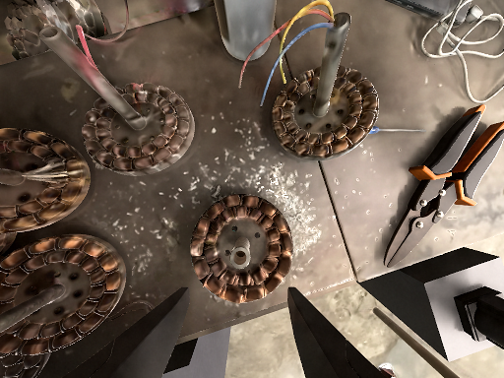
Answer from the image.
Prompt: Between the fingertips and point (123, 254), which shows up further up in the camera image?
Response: Point (123, 254).

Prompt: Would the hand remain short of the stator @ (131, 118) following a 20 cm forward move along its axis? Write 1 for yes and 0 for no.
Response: 0

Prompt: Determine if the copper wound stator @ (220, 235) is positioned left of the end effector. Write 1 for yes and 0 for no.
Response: 1

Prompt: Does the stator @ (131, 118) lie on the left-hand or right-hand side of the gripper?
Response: Left.

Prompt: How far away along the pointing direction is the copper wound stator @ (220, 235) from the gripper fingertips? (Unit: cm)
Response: About 11.7 cm.

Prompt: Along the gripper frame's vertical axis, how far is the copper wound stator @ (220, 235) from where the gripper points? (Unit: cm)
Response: 1.7 cm down.

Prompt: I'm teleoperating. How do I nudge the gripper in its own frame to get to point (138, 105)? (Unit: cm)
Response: 15.1 cm left, 16.0 cm up, 14.6 cm forward.

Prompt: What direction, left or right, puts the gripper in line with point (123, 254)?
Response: Left.

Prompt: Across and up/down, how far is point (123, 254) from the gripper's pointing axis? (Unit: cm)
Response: 19.6 cm left, 6.2 cm down.

